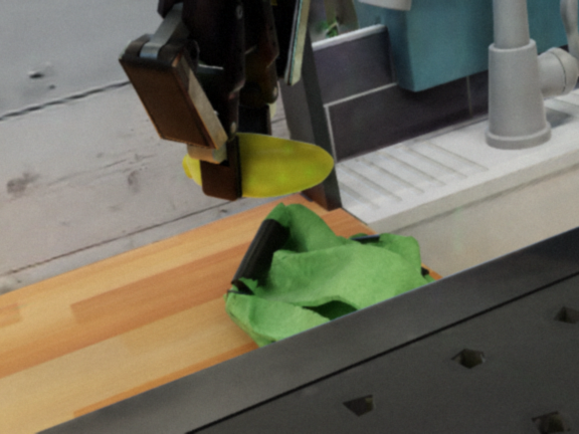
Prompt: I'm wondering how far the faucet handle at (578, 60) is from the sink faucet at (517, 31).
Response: About 6.9 centimeters apart.

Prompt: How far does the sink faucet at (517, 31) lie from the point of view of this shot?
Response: The camera is 63.3 centimeters from the sink faucet at (517, 31).

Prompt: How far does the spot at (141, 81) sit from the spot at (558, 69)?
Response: About 38.6 centimeters.

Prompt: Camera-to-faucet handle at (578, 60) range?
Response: Roughly 67.0 centimeters from the viewpoint.

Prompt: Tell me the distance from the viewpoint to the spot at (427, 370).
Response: About 17.6 centimeters from the camera.

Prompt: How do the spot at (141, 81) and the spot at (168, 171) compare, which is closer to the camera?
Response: The spot at (141, 81), it seems.

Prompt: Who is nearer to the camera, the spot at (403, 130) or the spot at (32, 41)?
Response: The spot at (32, 41) is the nearer one.

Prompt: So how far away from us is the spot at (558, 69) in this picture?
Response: Close to 65.4 centimeters.

